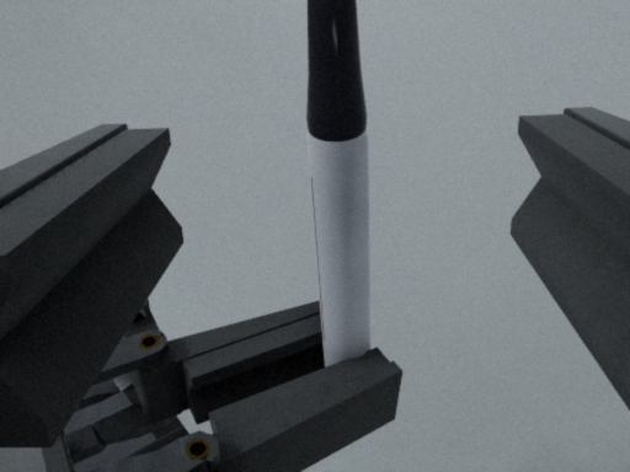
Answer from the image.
How far would I have to move to get from the white marker at (337, 139) to the surface at (108, 117) in a straight line? In cm, please. Tell me briefly.
Answer: About 38.9 cm, straight-line.
How far would I have to move to get from the surface at (96, 220) to the surface at (190, 302) in a straight line? In cm, please. Tell me briefly.
Answer: About 39.7 cm, straight-line.
How far would I have to move to get from the surface at (273, 347) to the surface at (218, 220) in a straight line? In cm, please. Tell me briefly.
Answer: About 26.4 cm, straight-line.
How far would I have to move to get from the surface at (340, 12) to the surface at (46, 116) in a straight line? In cm, please. Tell me briefly.
Answer: About 46.1 cm, straight-line.
